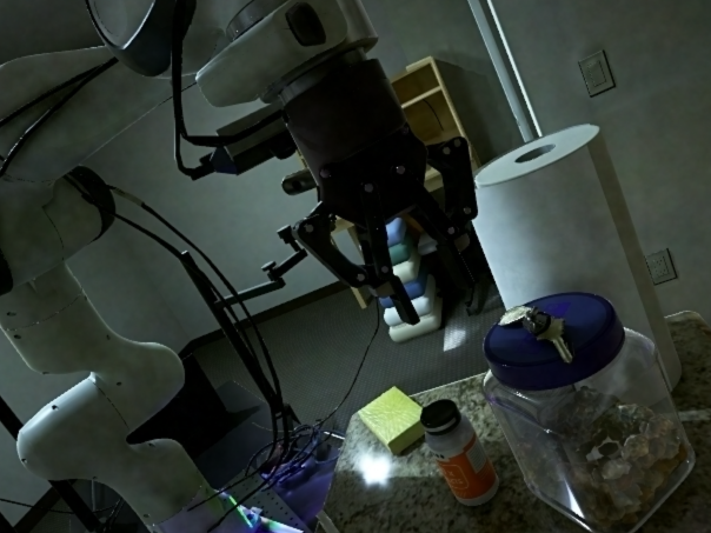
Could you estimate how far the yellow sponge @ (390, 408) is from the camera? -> 734 mm
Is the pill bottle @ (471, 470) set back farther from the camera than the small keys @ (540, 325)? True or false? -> True
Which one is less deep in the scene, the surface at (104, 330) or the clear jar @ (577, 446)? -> The clear jar @ (577, 446)
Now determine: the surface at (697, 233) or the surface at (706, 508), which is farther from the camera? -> The surface at (697, 233)
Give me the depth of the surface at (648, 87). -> 1589 mm
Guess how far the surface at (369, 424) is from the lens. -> 726 mm
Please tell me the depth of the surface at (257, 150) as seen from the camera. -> 404 mm
